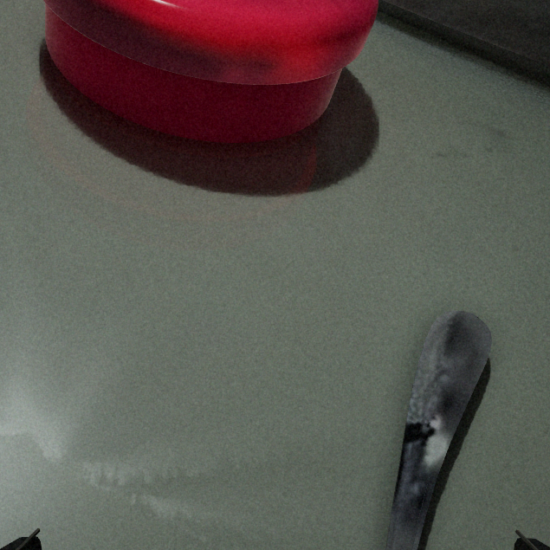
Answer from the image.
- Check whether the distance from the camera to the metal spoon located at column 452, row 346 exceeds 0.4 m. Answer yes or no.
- no
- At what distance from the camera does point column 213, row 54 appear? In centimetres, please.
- around 23.6 cm
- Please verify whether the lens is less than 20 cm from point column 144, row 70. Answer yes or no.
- no
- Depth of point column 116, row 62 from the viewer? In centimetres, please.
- around 25.1 cm
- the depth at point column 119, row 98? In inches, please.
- around 10.3 in
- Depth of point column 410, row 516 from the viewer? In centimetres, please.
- around 18.0 cm
